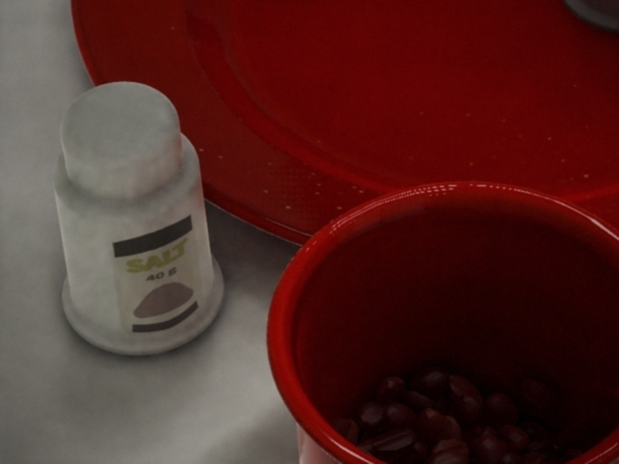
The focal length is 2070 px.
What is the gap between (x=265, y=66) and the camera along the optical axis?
0.64 metres

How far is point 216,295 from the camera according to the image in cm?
57.1

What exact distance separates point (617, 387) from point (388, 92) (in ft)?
0.52

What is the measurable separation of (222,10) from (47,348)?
13.9cm

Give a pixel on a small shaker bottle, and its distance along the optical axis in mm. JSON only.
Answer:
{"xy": [144, 250], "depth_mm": 536}

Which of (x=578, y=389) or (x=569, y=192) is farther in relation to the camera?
(x=569, y=192)

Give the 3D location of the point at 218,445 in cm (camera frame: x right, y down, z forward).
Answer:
(-2.4, 5.6, 54.1)

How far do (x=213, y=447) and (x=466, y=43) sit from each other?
16.6 centimetres

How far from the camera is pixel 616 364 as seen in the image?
1.619ft

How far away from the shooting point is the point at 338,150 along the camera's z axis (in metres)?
0.61

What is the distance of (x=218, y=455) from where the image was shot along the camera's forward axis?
53.9 cm

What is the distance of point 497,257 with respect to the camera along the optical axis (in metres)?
0.50

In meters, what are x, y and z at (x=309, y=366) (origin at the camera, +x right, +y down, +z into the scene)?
(0.000, 0.032, 0.491)

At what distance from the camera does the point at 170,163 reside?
52.7 centimetres

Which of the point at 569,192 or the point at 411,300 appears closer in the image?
the point at 411,300

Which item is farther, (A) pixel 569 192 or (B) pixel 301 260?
(A) pixel 569 192

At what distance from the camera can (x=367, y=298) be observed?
0.50 m

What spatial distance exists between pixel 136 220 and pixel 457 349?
0.289ft
